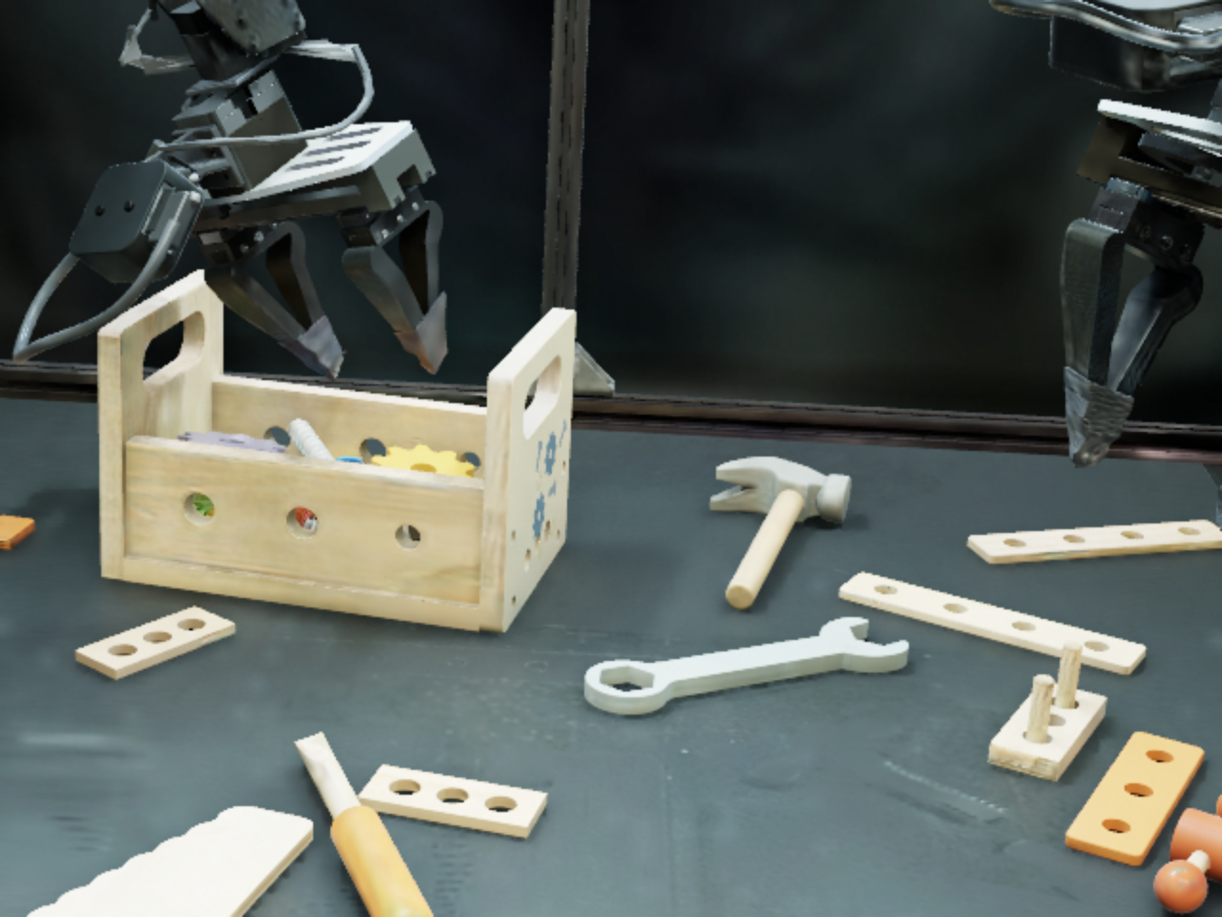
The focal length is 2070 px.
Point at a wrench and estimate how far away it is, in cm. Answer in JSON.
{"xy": [850, 631], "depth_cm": 99.2}
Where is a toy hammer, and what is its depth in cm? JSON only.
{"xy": [778, 478], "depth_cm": 113.8}
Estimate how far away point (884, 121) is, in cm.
124.3
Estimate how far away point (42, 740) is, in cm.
86.4
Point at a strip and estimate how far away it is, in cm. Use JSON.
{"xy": [1093, 822], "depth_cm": 83.6}
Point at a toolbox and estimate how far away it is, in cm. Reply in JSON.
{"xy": [453, 585], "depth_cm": 98.9}
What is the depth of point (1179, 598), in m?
1.078
